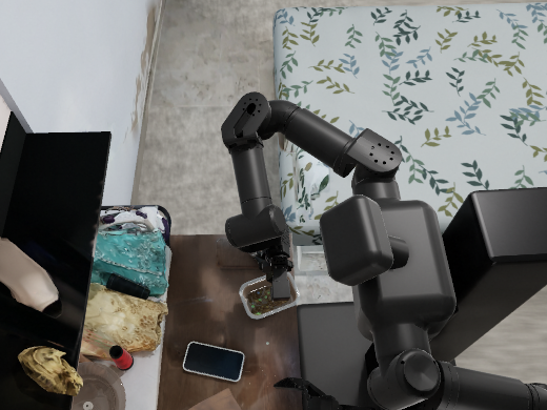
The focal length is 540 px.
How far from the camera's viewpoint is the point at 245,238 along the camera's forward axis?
1.21 m

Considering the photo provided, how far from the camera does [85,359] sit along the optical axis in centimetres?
137.5

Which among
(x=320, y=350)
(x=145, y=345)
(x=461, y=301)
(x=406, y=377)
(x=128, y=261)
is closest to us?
(x=406, y=377)

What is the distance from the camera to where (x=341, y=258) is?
96.1 cm

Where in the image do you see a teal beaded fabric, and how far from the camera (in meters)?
(119, 251), 1.527 meters

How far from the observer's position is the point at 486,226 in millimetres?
956

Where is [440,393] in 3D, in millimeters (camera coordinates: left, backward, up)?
(-295, -961, -335)

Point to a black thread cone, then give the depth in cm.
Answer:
[117,283], 143.9 cm

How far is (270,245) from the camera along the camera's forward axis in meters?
1.26

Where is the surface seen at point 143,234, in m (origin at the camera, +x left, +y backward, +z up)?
(0.373, -1.532, -0.086)

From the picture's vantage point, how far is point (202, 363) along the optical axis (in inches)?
57.00

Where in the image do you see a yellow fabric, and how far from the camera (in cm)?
(52, 372), 110.6 cm

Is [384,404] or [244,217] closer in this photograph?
[384,404]

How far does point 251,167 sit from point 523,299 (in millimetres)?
629

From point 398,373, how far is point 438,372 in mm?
71

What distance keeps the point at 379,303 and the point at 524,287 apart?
0.940ft

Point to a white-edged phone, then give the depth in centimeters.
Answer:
[220,361], 145.1 centimeters

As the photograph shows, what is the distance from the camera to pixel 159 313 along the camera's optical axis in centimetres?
144.6

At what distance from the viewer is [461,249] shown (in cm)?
104.0

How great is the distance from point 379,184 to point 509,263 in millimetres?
310

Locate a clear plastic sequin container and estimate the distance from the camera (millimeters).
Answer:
[256,283], 1534 millimeters

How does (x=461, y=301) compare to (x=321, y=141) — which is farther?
(x=321, y=141)
